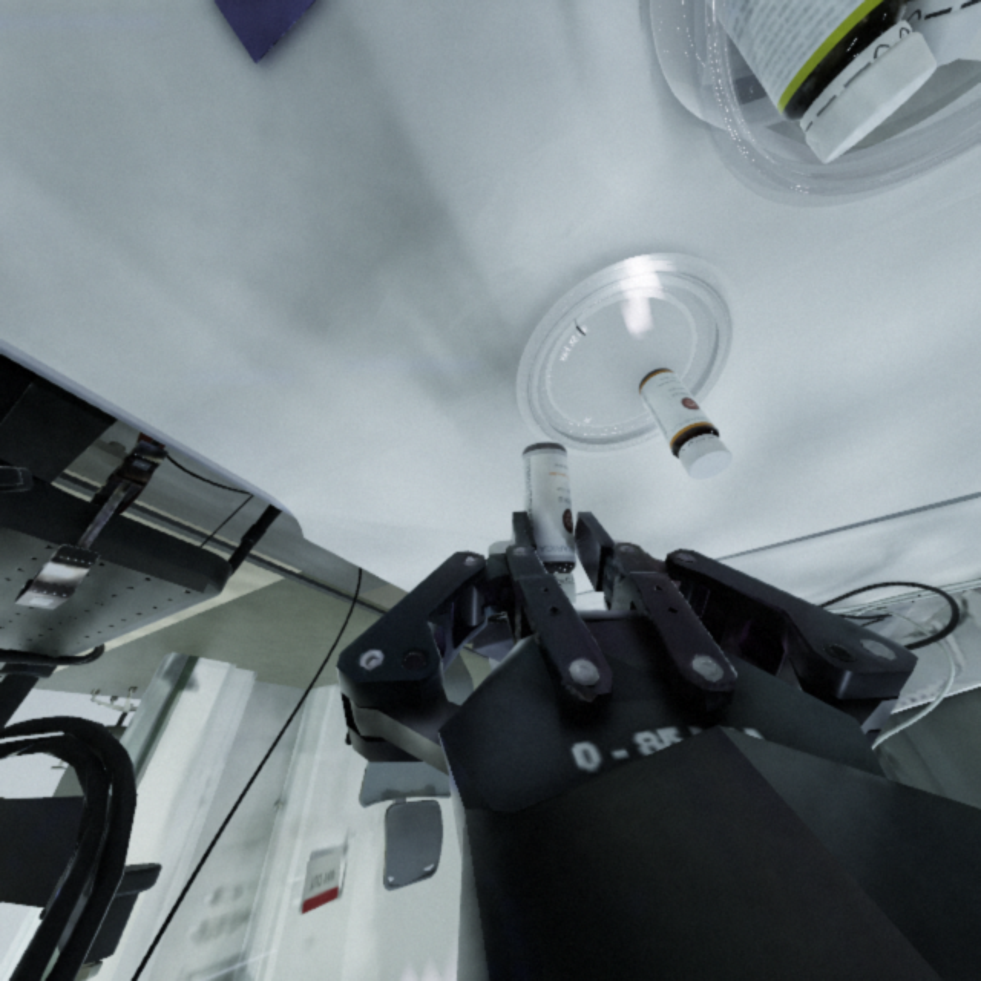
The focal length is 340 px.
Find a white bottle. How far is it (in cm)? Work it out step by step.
Pixel: (540, 495)
Endpoints: (524, 509), (571, 506)
Apparent size = sqrt((571 - 524)^2 + (509 - 506)^2) = 47 px
Real size: about 2.3 cm
Depth = focal length * real size / apparent size = 340 * 2.3 / 47 = 16.6 cm
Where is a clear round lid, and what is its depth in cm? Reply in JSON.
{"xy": [607, 336], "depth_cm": 20.1}
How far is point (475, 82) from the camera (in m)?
0.127
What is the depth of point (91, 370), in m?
0.205
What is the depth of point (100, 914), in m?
0.064
